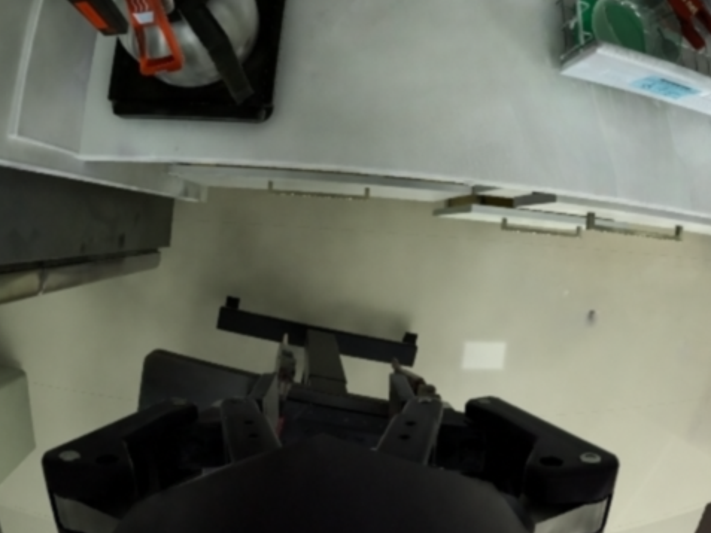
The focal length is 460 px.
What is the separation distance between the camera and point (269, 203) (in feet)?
4.522

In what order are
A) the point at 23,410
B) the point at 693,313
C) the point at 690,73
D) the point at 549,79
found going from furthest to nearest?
1. the point at 693,313
2. the point at 23,410
3. the point at 549,79
4. the point at 690,73

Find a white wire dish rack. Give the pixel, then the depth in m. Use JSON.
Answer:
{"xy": [605, 64], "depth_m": 0.472}

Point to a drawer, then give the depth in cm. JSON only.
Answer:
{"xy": [543, 200], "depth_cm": 67.1}

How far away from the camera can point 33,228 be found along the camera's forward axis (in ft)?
1.939

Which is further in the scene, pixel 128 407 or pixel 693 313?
pixel 693 313

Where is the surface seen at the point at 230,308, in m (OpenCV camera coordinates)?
(-0.361, 0.124, 1.300)

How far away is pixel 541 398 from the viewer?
1.527m

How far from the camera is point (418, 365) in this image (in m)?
1.469

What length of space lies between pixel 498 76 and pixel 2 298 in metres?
0.756

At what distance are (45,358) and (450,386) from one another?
55.46 inches

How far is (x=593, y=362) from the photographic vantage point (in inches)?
60.51

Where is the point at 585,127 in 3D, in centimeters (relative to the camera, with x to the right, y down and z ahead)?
(32.7, -19.5, 58.2)

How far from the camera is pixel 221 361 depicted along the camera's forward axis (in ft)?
4.620

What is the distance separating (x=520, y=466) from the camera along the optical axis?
0.116 metres

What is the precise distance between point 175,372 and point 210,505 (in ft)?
1.977

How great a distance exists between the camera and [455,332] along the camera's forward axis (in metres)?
1.471

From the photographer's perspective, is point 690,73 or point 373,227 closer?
point 690,73

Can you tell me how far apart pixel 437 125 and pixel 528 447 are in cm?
50.9
